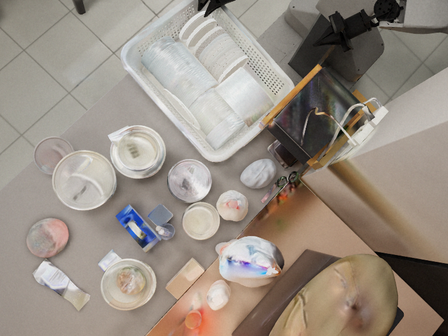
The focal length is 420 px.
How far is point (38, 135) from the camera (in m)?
2.059
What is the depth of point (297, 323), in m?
0.916
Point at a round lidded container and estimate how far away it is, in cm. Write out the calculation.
Pixel: (187, 174)
Edges: (167, 181), (211, 181)
Span in the image = 211 − 167 = 44 px
True span ≈ 13.1 cm
Distance = focal length × true span / span in the image = 420 × 13.1 / 44 = 125.0 cm
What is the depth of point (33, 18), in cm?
211.2
